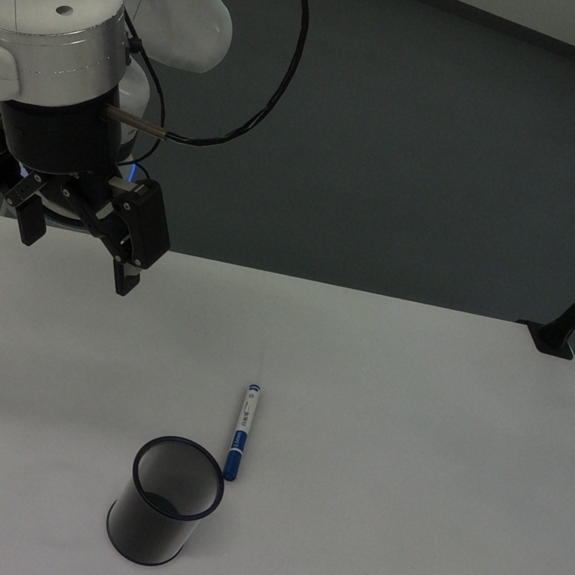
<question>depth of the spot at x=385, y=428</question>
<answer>Around 44.3 inches</answer>
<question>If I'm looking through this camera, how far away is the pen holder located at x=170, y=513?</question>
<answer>Around 30.7 inches</answer>
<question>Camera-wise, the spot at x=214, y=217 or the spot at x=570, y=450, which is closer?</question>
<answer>The spot at x=570, y=450</answer>
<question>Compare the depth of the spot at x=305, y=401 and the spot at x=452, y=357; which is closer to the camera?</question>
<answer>The spot at x=305, y=401</answer>
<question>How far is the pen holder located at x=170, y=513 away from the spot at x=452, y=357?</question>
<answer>Around 24.9 inches</answer>
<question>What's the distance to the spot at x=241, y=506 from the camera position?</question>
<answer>Around 37.1 inches</answer>
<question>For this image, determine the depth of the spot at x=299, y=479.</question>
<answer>Around 39.5 inches</answer>
